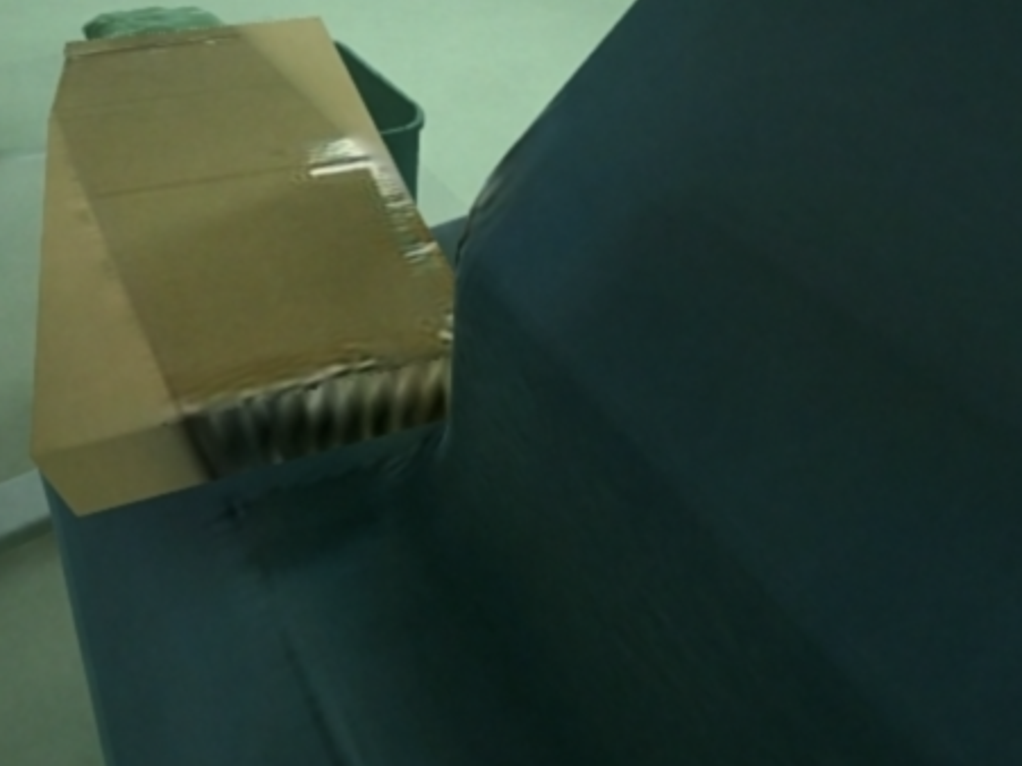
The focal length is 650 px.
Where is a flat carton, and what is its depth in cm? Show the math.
Pixel: (223, 307)
Edges: (38, 282), (434, 241)
Size in pixels = sqrt((434 - 38)^2 + (282 - 241)^2) = 398 px
Real size: about 19.0 cm
Distance from the camera = focal length * real size / size in pixels = 650 * 19.0 / 398 = 31.0 cm
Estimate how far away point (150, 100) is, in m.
0.438
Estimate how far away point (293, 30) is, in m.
0.527
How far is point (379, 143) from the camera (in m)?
0.403
